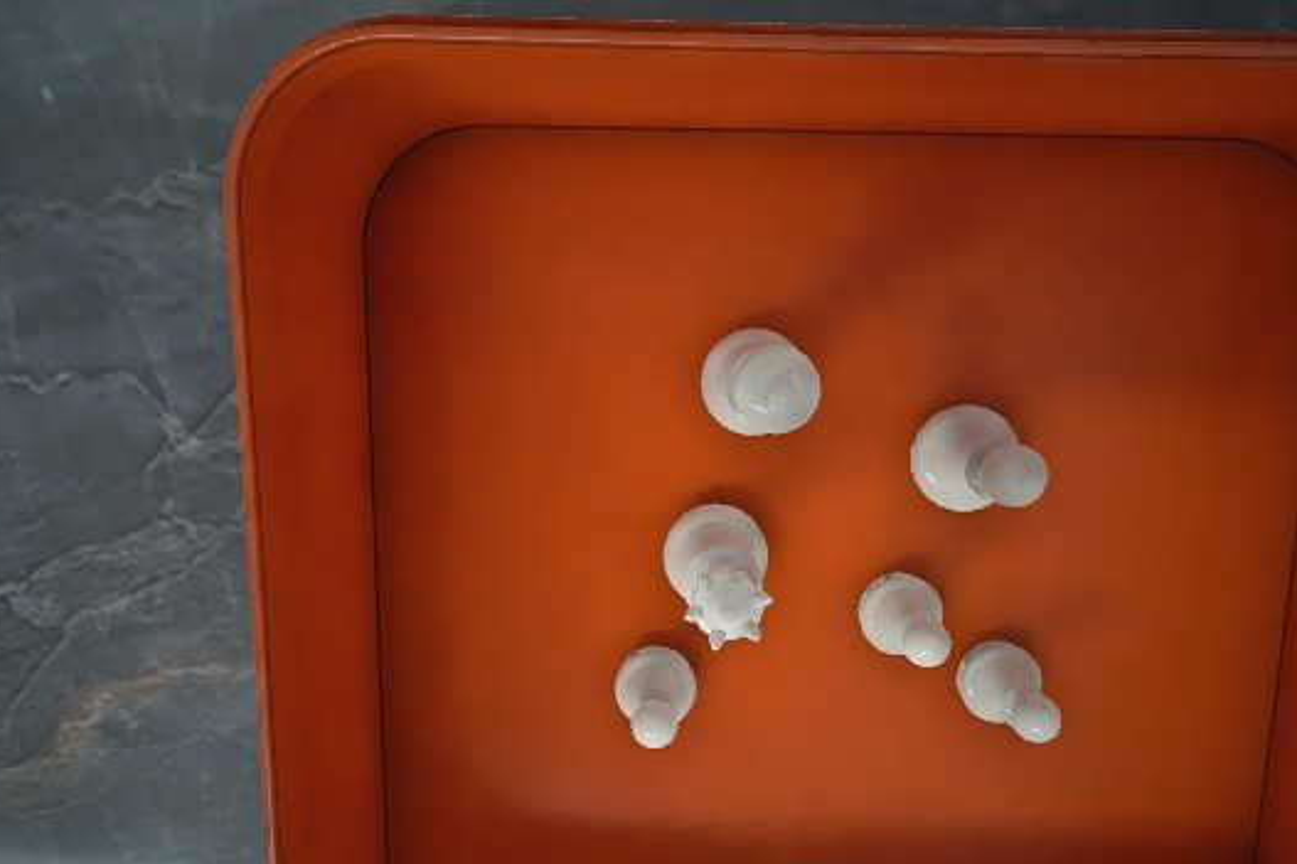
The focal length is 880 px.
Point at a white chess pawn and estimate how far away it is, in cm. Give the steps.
Position in the image: (1017, 695)
Endpoints: (996, 722), (1030, 655)
Apparent size = sqrt((1030 - 996)^2 + (722 - 655)^2) = 75 px
Actual size: about 1.5 cm
Depth = focal length * actual size / apparent size = 880 * 1.5 / 75 = 17.6 cm
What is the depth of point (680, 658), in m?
0.173
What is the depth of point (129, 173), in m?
0.167
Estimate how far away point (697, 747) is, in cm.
18.1
